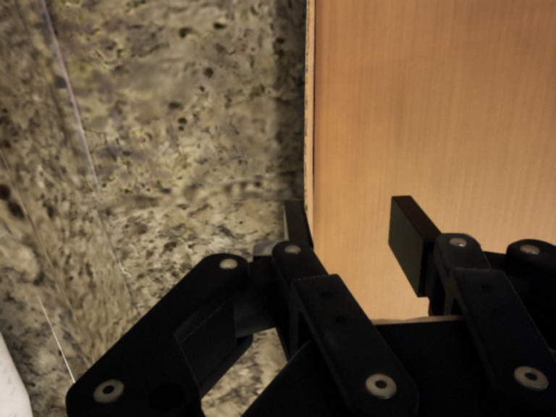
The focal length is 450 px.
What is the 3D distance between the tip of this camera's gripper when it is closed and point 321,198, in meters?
0.156

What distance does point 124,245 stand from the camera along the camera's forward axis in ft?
1.147

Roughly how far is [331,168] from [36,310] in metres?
0.205

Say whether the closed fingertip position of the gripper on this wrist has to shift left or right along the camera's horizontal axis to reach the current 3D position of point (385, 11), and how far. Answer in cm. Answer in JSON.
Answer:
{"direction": "right", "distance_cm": 4.1}

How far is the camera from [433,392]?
0.081 m

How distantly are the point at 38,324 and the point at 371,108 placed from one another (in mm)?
242

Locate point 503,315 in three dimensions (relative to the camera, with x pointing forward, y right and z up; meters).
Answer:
(0.091, 0.046, -0.022)

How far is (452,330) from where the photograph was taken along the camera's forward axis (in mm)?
97

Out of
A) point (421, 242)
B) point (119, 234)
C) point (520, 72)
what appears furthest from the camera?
point (119, 234)

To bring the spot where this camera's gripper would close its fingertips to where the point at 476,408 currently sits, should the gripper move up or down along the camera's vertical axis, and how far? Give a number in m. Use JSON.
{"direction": "down", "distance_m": 0.030}

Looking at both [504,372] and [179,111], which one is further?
[179,111]

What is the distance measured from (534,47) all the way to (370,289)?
0.205 metres

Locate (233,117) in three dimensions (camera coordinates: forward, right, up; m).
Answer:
(0.312, -0.031, 0.063)

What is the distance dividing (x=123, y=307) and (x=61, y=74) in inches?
6.97

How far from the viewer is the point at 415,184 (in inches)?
12.81

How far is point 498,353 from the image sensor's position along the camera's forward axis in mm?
81

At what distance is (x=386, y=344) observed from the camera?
0.084m

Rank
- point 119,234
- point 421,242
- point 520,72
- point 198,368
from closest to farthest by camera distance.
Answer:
point 198,368 → point 421,242 → point 520,72 → point 119,234

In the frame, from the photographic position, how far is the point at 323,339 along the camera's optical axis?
86 millimetres

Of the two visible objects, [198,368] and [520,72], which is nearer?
[198,368]

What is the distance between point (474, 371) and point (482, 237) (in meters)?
0.282

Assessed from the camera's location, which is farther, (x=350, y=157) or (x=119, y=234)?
(x=119, y=234)

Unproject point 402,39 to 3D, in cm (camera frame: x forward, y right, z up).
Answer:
(28.9, 8.1, 10.9)

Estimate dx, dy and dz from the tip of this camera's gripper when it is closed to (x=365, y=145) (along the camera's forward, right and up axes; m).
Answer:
(0.140, 0.035, 0.050)

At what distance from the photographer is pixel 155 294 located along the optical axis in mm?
366

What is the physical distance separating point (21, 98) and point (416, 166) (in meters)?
0.263

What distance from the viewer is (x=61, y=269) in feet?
0.917
